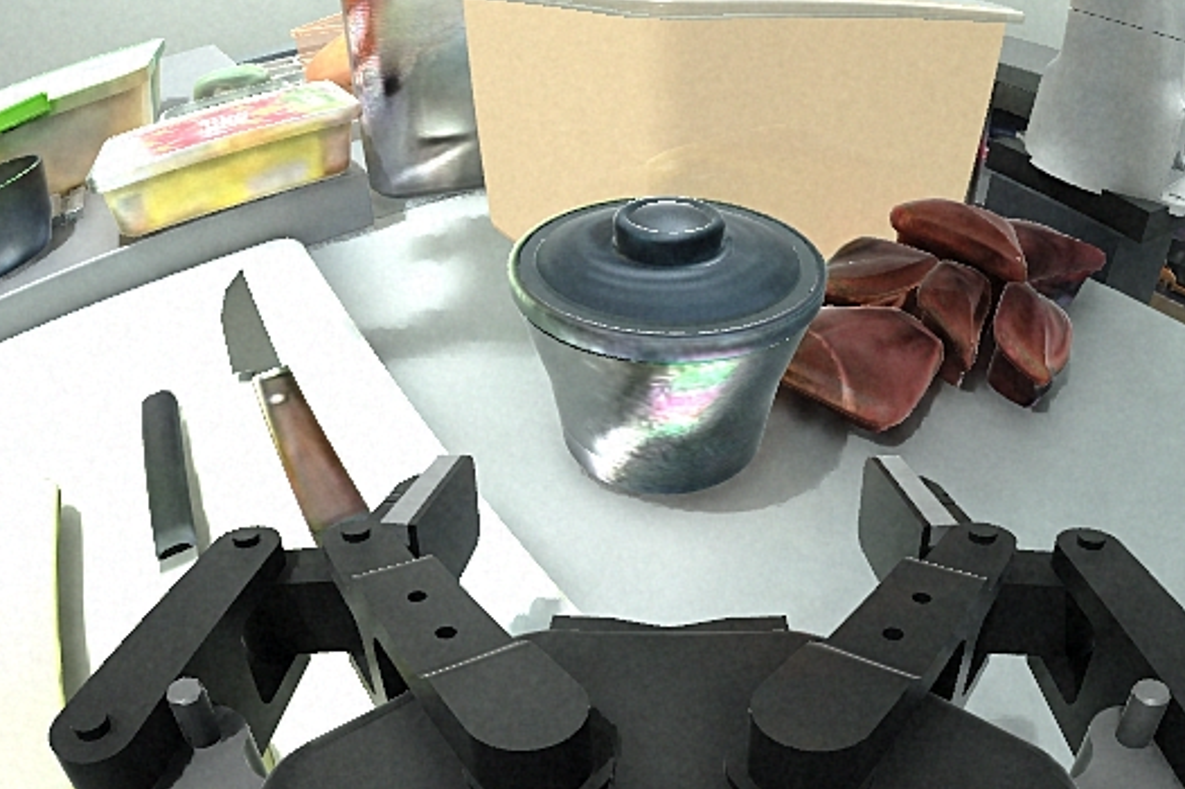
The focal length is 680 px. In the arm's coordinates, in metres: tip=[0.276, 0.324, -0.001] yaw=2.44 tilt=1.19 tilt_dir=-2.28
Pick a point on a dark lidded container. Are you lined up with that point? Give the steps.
Dark lidded container: at (679, 429)
Where the gripper would land if lowered vertically: (663, 634)
Offset right in the image ≈ 0.003 m
Offset up in the image ≈ 0.049 m
Image right, in the arm's axes = (cos(yaw), sin(yaw)) = (cos(2.44), sin(2.44)) = (-0.764, 0.645)
Image up, in the arm's axes = (-sin(yaw), cos(yaw)) = (-0.645, -0.764)
Move = offset right · image right + offset up · image up = 0.003 · (-0.764, 0.645) + 0.049 · (-0.645, -0.764) = (-0.034, -0.036) m
New position = tip + move = (0.276, 0.324) + (-0.034, -0.036) = (0.242, 0.288) m
Distance to move = √((-0.034)² + (-0.036)²) = 0.050 m
Lined up (within 0.02 m)? 0.050 ≥ 0.02, so no
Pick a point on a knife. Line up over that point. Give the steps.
Knife: at (321, 494)
Where the gripper would land if lowered vertically: (663, 634)
Offset right in the image ≈ -0.108 m
Offset up in the image ≈ 0.024 m
Image right, in the arm's axes = (cos(yaw), sin(yaw)) = (cos(2.44), sin(2.44)) = (-0.764, 0.645)
Image up, in the arm's axes = (-sin(yaw), cos(yaw)) = (-0.645, -0.764)
Move = offset right · image right + offset up · image up = -0.108 · (-0.764, 0.645) + 0.024 · (-0.645, -0.764) = (0.067, -0.088) m
New position = tip + move = (0.276, 0.324) + (0.067, -0.088) = (0.343, 0.236) m
Distance to move = √(0.067² + (-0.088)²) = 0.111 m
Lined up before the move (within 0.02 m)? 0.111 ≥ 0.02, so no
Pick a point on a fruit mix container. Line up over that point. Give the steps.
Fruit mix container: at (224, 131)
Where the gripper would land if lowered vertically: (663, 634)
Offset right in the image ≈ -0.266 m
Offset up in the image ≈ 0.235 m
Image right, in the arm's axes = (cos(yaw), sin(yaw)) = (cos(2.44), sin(2.44)) = (-0.764, 0.645)
Image up, in the arm's axes = (-sin(yaw), cos(yaw)) = (-0.645, -0.764)
Move = offset right · image right + offset up · image up = -0.266 · (-0.764, 0.645) + 0.235 · (-0.645, -0.764) = (0.052, -0.351) m
New position = tip + move = (0.276, 0.324) + (0.052, -0.351) = (0.328, -0.027) m
Distance to move = √(0.052² + (-0.351)²) = 0.355 m
Lined up before the move (within 0.02 m)? 0.355 ≥ 0.02, so no
